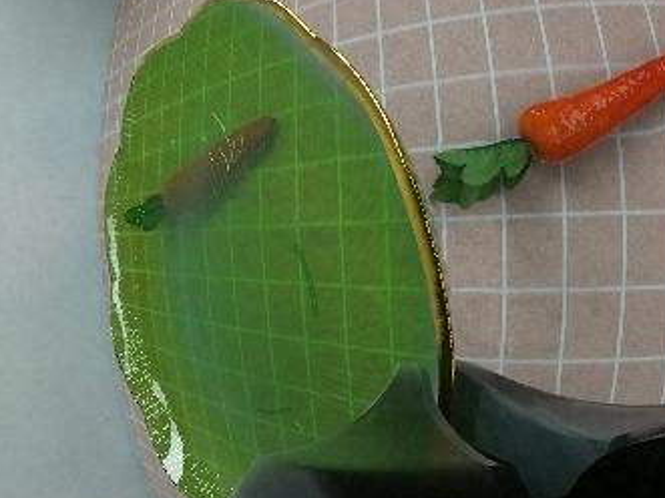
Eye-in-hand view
1. Give the depth of the orange carrot at (633, 91) relative to the camera.
Approximately 0.147 meters.
2. 0.4 meters: is point (605, 177) farther than that from the camera?
Nope.
3. At what distance from the camera does point (398, 59) appear?
0.245 meters, roughly.
4. Which is closest to the camera between point (465, 187) and point (499, 298)?
Point (465, 187) is closer to the camera.
5. what depth is point (479, 77) at
Estimated at 0.218 meters.
